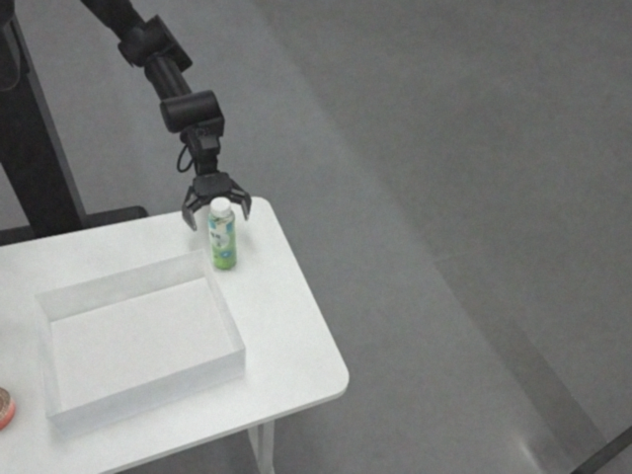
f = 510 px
Which is further off, the white capped bottle located at (229, 259) or the white bin located at (88, 360)?
the white capped bottle
If I'm looking through this camera, how far away is the point at (408, 169)?
2.74 m
Need depth of the point at (17, 48) from the camera.
1.19 m
